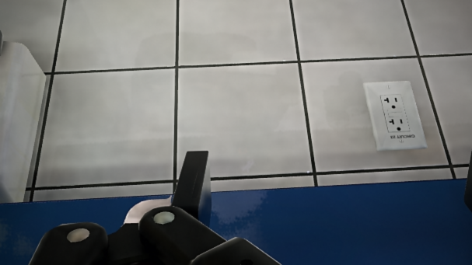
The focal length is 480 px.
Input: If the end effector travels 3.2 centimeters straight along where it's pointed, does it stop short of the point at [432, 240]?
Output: yep
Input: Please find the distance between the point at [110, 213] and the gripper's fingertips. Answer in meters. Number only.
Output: 0.164
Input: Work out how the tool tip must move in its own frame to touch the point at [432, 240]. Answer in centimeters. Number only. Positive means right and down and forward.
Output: 7.7, 9.0, 7.8
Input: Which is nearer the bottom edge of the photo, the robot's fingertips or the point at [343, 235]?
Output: the point at [343, 235]
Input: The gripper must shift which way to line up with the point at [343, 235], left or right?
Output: right
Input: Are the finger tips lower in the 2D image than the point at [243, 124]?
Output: yep
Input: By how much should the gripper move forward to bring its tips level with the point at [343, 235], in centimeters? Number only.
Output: 8.1
